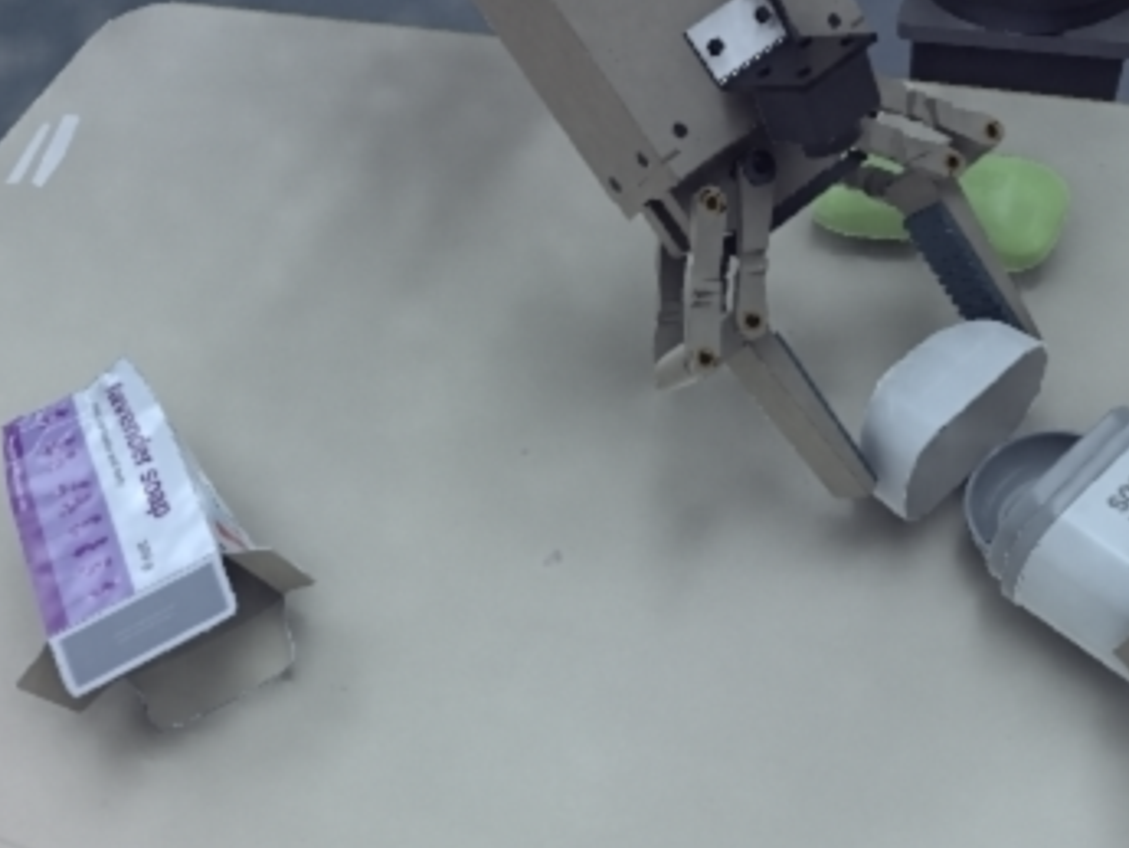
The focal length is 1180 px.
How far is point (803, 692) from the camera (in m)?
0.348
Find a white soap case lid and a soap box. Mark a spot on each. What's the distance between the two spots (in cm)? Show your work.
White soap case lid: at (908, 440), depth ≈ 34.1 cm
Soap box: at (125, 512), depth ≈ 37.3 cm
Gap in the image plane ≈ 24.1 cm
Depth gap = 37.3 - 34.1 = 3.2 cm
Total distance = sqrt(gap in the image plane^2 + depth gap^2) = sqrt(24.1^2 + 3.2^2) = 24.3 cm
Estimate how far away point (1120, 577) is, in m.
0.309
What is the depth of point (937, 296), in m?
0.427
